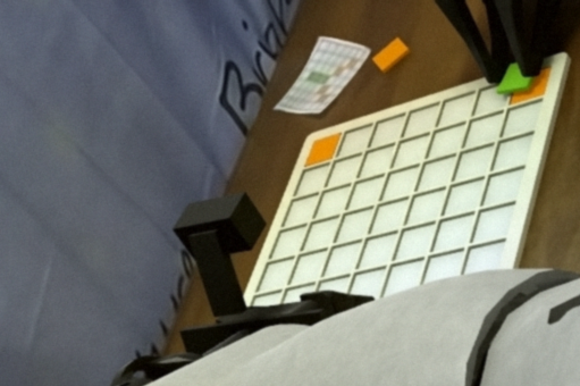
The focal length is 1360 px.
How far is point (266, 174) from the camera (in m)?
1.051
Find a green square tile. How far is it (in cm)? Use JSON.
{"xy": [510, 83], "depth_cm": 89.9}
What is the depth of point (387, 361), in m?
0.423
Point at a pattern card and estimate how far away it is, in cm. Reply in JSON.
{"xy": [337, 56], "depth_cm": 109.8}
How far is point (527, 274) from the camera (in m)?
0.419
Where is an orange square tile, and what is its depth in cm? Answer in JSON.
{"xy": [397, 49], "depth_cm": 104.1}
